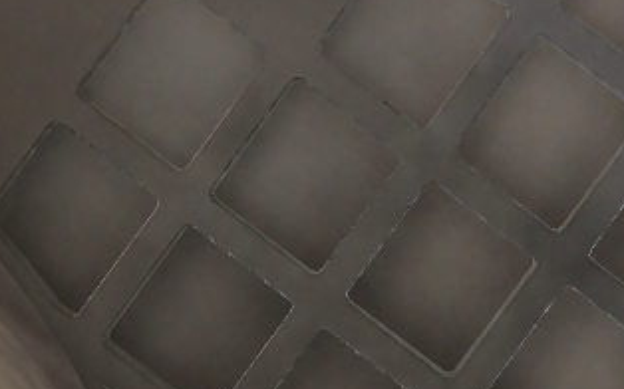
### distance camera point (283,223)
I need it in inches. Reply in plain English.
Point (283,223) appears at a camera distance of 5.0 in.

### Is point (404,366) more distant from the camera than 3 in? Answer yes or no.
Yes

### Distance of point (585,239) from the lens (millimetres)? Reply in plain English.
Measured from the camera, point (585,239) is 122 mm away.

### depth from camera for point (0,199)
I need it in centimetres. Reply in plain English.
Point (0,199) appears at a camera distance of 12.9 cm.

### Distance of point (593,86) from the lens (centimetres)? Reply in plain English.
From the viewpoint of this photo, point (593,86) is 12.5 cm away.

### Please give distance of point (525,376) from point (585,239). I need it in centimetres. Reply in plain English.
As the crow flies, point (525,376) to point (585,239) is 1.3 cm.

